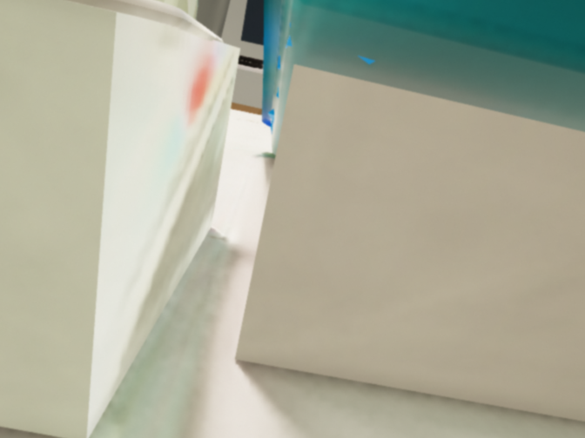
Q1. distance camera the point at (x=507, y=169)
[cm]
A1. 11.2 cm

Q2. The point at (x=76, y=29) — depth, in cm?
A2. 6.8 cm

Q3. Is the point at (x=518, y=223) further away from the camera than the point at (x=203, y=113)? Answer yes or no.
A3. No

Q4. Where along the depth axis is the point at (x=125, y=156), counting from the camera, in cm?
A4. 8.4 cm

